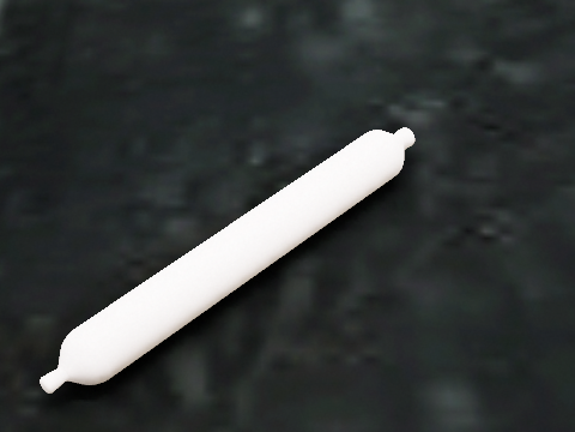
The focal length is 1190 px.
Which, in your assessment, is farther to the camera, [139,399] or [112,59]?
[112,59]

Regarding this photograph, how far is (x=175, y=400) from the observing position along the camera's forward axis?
21.9 cm

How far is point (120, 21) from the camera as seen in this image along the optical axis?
0.291 metres

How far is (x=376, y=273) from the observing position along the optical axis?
0.792 ft

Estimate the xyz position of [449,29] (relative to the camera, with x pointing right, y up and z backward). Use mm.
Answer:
(40, 46, -294)

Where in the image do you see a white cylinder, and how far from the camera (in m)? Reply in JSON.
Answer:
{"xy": [241, 257], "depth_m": 0.229}

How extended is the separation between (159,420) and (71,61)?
0.101 metres

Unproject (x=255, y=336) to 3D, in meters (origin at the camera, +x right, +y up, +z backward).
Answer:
(-0.006, -0.023, -0.230)

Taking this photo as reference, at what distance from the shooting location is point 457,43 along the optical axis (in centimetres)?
29.1

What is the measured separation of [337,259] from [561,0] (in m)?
0.106

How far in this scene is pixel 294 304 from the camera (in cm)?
23.5

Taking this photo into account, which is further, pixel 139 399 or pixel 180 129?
pixel 180 129

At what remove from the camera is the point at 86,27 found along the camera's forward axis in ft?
0.948

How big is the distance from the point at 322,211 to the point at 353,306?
20 millimetres

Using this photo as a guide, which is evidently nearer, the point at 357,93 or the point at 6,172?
the point at 6,172

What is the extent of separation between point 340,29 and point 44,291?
103mm

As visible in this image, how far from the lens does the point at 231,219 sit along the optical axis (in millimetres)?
250

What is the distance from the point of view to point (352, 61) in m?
0.284
